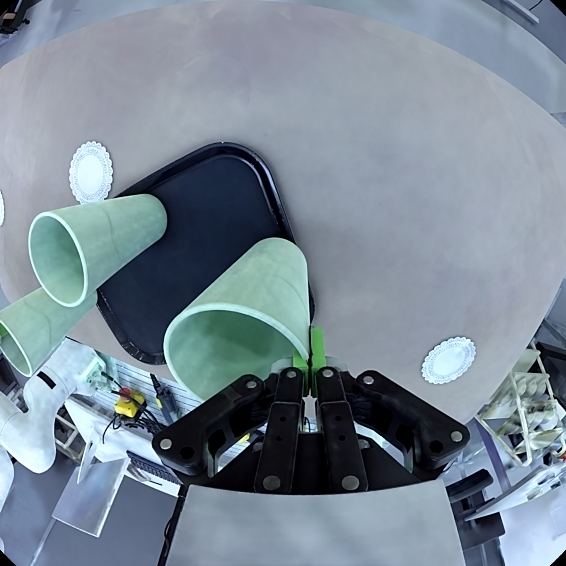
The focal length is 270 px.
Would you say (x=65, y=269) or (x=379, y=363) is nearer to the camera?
(x=65, y=269)

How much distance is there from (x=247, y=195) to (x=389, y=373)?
0.330m

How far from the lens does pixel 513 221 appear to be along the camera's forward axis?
0.259 m

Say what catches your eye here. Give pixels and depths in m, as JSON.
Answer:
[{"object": "white coaster", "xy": [457, 357], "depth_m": 0.355}, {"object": "green cup", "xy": [59, 249], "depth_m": 0.208}]

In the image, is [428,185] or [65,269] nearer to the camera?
[65,269]

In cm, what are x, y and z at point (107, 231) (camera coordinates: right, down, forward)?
(-15.4, -4.5, 19.7)

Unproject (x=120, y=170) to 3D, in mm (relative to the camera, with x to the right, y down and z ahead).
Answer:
(-218, -151, 294)

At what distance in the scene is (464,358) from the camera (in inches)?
13.96

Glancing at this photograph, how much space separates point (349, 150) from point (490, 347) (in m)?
0.379

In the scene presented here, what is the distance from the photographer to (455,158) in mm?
244

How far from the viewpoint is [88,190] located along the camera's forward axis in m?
0.307

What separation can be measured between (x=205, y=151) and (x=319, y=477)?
0.299 metres

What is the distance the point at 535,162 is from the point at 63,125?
27.13 inches

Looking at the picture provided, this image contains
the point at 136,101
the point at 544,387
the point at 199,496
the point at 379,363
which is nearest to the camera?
the point at 199,496

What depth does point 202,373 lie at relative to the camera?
0.174 metres

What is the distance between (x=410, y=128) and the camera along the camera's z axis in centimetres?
23.9

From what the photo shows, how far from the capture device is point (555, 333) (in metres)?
0.990

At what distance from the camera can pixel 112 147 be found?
28.0cm
